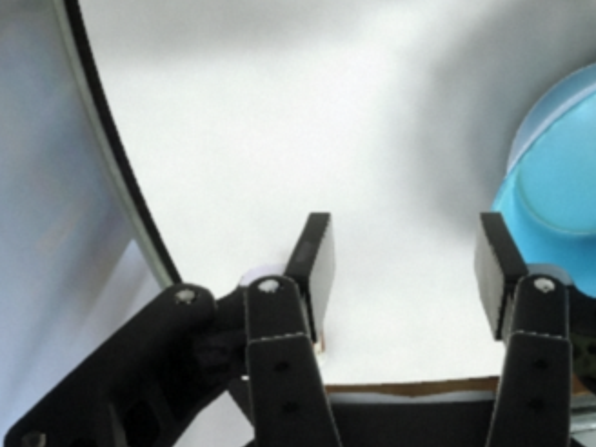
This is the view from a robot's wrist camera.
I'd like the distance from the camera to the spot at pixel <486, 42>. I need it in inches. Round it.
Roughly 8 inches.
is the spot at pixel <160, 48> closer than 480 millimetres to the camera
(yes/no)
Yes.
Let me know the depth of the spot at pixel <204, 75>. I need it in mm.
Roughly 238 millimetres.
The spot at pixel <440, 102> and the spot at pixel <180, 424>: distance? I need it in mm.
Roughly 198 millimetres.
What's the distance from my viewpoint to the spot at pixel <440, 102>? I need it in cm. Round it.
Roughly 22 centimetres.
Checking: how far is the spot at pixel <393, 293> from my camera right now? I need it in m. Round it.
Roughly 0.32 metres.
